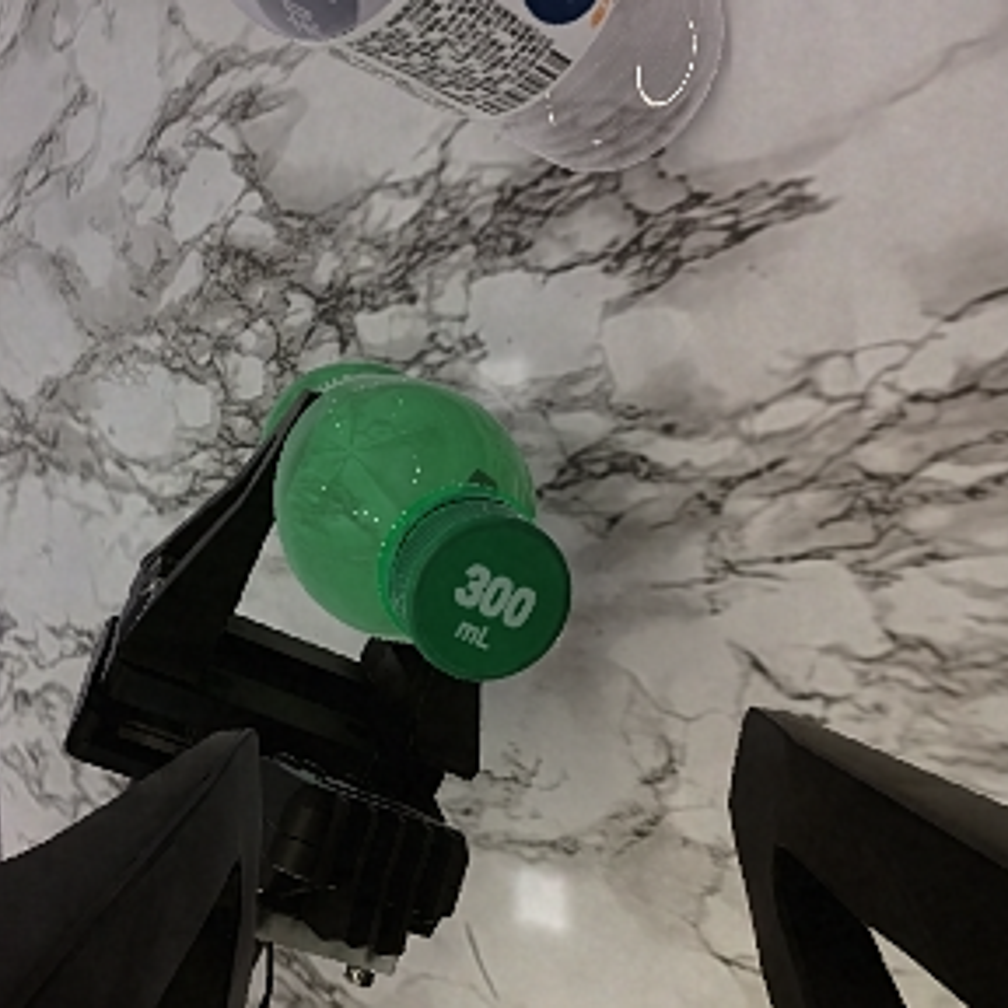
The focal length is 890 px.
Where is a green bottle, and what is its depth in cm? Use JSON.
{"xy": [369, 425], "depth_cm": 19.0}
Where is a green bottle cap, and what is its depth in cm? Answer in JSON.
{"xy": [516, 600], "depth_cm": 15.1}
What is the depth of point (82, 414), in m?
0.522
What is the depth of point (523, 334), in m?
0.320
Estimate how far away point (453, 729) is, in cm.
23.0
